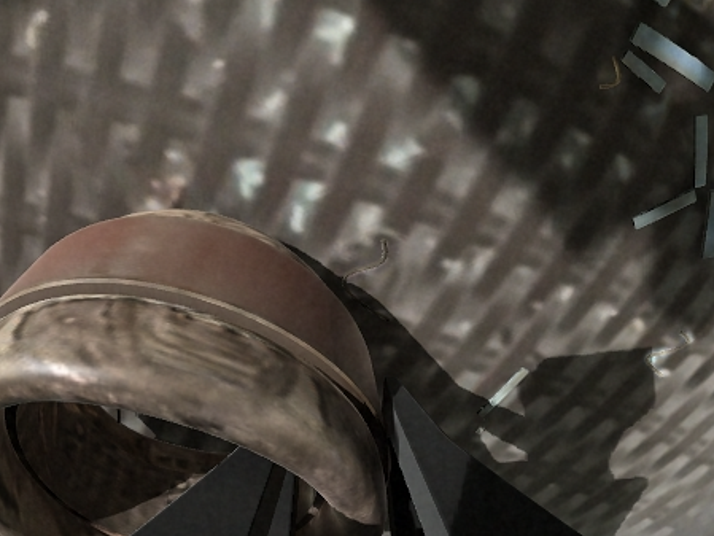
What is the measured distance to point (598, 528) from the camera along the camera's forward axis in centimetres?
18.0

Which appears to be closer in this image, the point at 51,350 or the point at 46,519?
the point at 51,350

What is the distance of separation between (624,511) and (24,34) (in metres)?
0.287

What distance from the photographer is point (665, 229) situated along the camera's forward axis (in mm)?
116

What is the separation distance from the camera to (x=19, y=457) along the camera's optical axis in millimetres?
82

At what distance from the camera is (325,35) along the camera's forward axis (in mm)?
92

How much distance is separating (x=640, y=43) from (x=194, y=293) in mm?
108

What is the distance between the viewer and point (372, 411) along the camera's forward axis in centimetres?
8.3

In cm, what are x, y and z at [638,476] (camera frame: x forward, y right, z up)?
(16.5, 12.7, -9.4)

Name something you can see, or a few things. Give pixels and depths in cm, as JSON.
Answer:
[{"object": "hollow brown ring", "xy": [31, 372], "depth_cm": 5.1}, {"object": "narrow grey strip", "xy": [676, 204], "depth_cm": 10.8}]

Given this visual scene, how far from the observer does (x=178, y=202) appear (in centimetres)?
11.4

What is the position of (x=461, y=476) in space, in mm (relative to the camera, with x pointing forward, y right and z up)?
(63, 16, -31)

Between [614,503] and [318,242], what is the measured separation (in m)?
0.184

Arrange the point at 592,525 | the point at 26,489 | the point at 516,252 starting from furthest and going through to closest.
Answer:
1. the point at 592,525
2. the point at 516,252
3. the point at 26,489

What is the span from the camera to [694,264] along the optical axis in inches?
4.74

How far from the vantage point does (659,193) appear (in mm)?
109

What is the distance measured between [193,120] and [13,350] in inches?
2.74

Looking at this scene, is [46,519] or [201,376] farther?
[46,519]
